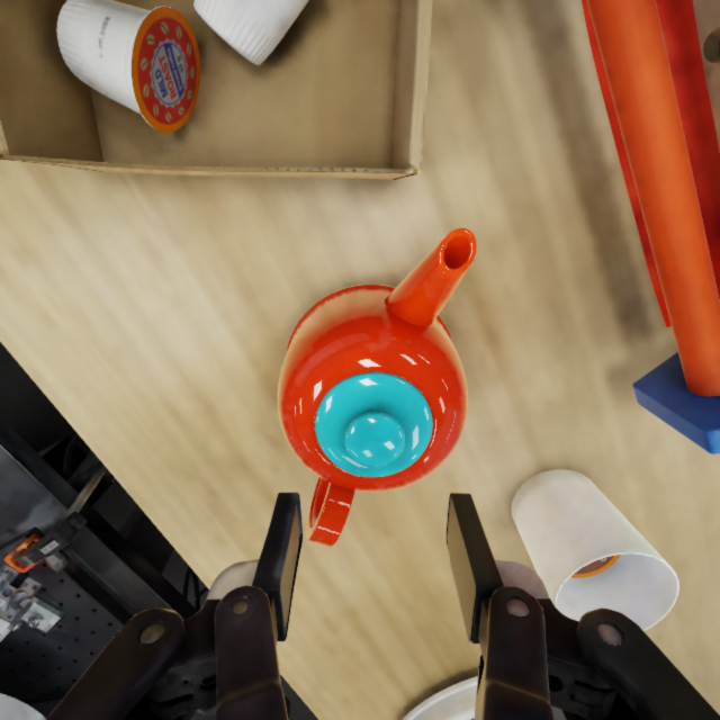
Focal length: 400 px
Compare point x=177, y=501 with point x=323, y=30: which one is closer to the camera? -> Point x=323, y=30.
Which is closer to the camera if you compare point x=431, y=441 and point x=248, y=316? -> Point x=431, y=441.
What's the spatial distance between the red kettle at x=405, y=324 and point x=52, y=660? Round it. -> 60 centimeters.
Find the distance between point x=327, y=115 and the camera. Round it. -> 22 centimeters.
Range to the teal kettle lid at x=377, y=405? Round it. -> 18 centimeters.
